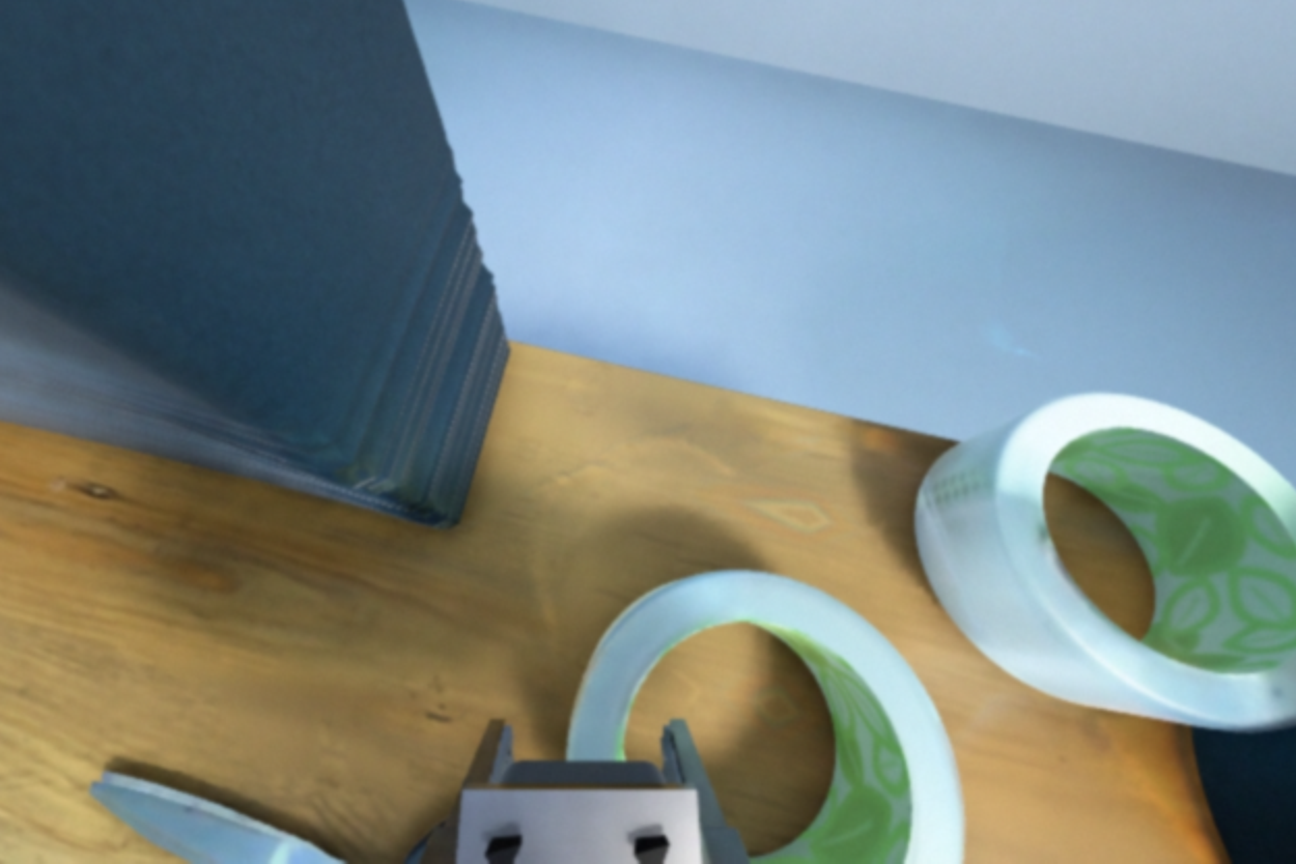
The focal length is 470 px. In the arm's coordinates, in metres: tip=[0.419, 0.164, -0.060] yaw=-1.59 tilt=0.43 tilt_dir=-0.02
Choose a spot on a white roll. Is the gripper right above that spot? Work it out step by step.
White roll: at (1282, 610)
Spot straight below the gripper: (588, 720)
Offset right in the image ≈ 0.219 m
Offset up in the image ≈ 0.036 m
Image right, in the arm's axes = (cos(yaw), sin(yaw)) = (cos(-1.59), sin(-1.59)) = (-0.019, -1.000)
Image up, in the arm's axes = (-sin(yaw), cos(yaw)) = (1.000, -0.019)
Move = offset right · image right + offset up · image up = 0.219 · (-0.019, -1.000) + 0.036 · (1.000, -0.019) = (0.032, -0.220) m
Target = tip + move = (0.419, 0.164) + (0.032, -0.220) = (0.451, -0.056) m
Length of the move = √(0.032² + (-0.220)²) = 0.222 m
Lined up (within 0.02 m)? 0.222 ≥ 0.02, so no
